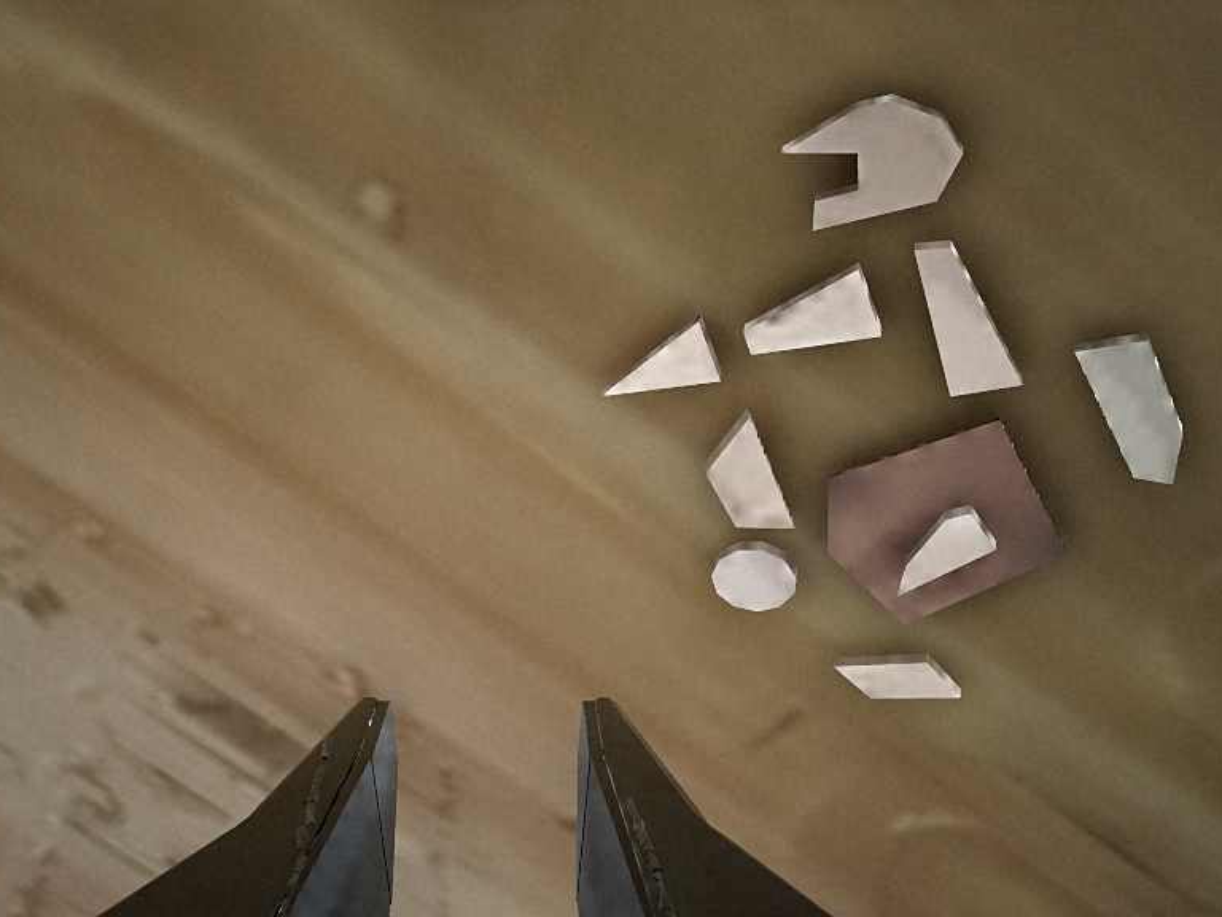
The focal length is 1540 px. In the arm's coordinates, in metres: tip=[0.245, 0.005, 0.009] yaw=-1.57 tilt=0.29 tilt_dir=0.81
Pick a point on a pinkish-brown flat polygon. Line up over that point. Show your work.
Pinkish-brown flat polygon: pixel (958, 476)
Spot straight below the gripper: (577, 419)
Error right in the picture ≈ 0.043 m
Error up in the picture ≈ 0.001 m
Picture right, in the arm's axes = (cos(yaw), sin(yaw)) = (cos(-1.57), sin(-1.57)) = (0.001, -1.000)
Picture up, in the arm's axes = (-sin(yaw), cos(yaw)) = (1.000, 0.001)
Move = error right × picture right + error up × picture up = 0.043 × (0.001, -1.000) + 0.001 × (1.000, 0.001) = (0.001, -0.043) m
Target = tip + move = (0.245, 0.005) + (0.001, -0.043) = (0.246, -0.038) m
Distance to move = √(0.001² + (-0.043)²) = 0.043 m
Lined up already (within 0.02 m)? 0.043 ≥ 0.02, so no
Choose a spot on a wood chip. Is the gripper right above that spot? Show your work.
Wood chip: pixel (947, 287)
Spot straight below the gripper: (577, 419)
Error right in the picture ≈ 0.038 m
Error up in the picture ≈ 0.024 m
Picture right, in the arm's axes = (cos(yaw), sin(yaw)) = (cos(-1.57), sin(-1.57)) = (0.001, -1.000)
Picture up, in the arm's axes = (-sin(yaw), cos(yaw)) = (1.000, 0.001)
Move = error right × picture right + error up × picture up = 0.038 × (0.001, -1.000) + 0.024 × (1.000, 0.001) = (0.024, -0.038) m
Target = tip + move = (0.245, 0.005) + (0.024, -0.038) = (0.269, -0.033) m
Distance to move = √(0.024² + (-0.038)²) = 0.045 m
Lined up (within 0.02 m)? 0.045 ≥ 0.02, so no
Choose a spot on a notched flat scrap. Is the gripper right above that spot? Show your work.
Notched flat scrap: pixel (893, 155)
Spot straight below the gripper: (577, 419)
Error right in the picture ≈ 0.031 m
Error up in the picture ≈ 0.037 m
Picture right, in the arm's axes = (cos(yaw), sin(yaw)) = (cos(-1.57), sin(-1.57)) = (0.001, -1.000)
Picture up, in the arm's axes = (-sin(yaw), cos(yaw)) = (1.000, 0.001)
Move = error right × picture right + error up × picture up = 0.031 × (0.001, -1.000) + 0.037 × (1.000, 0.001) = (0.037, -0.031) m
Target = tip + move = (0.245, 0.005) + (0.037, -0.031) = (0.282, -0.026) m
Distance to move = √(0.037² + (-0.031)²) = 0.048 m
Lined up (within 0.02 m)? 0.048 ≥ 0.02, so no
